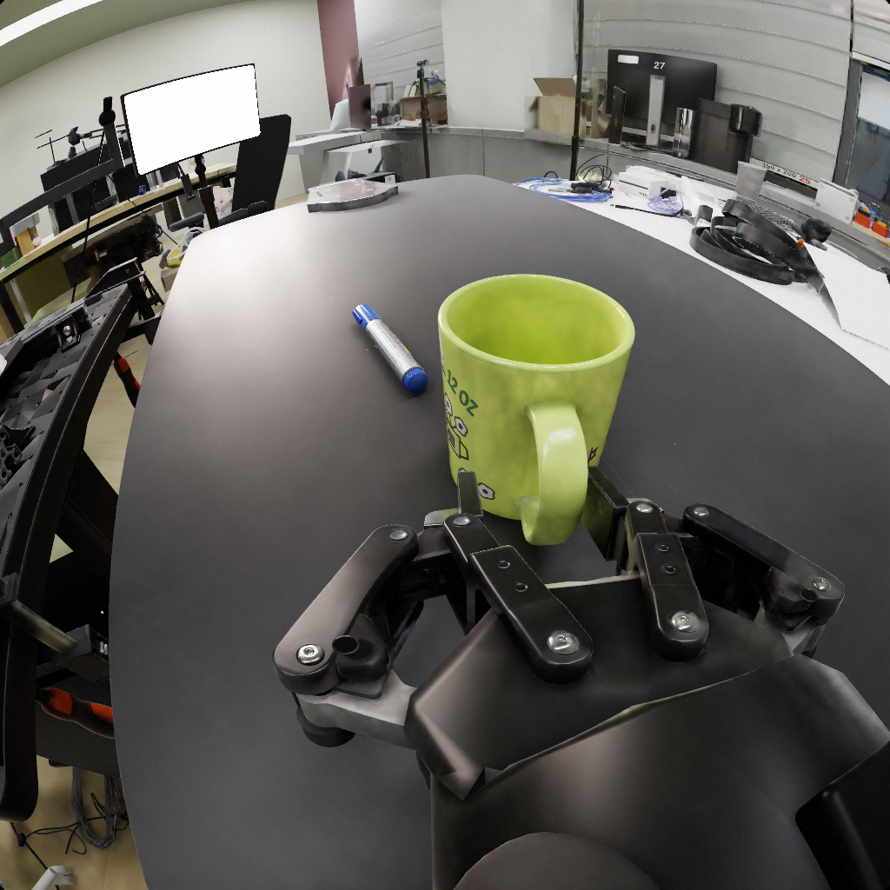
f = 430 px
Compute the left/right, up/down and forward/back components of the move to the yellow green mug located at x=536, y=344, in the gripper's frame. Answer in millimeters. 19 mm to the right; 48 mm up; 81 mm forward
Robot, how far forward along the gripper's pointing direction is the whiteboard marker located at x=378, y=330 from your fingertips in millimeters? around 184 mm
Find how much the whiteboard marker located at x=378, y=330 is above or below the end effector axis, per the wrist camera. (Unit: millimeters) 47 mm up
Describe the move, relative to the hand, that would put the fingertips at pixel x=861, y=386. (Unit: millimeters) 387 mm to the right; 33 mm up; 128 mm forward
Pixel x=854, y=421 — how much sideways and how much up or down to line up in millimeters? 321 mm to the right; 8 mm up
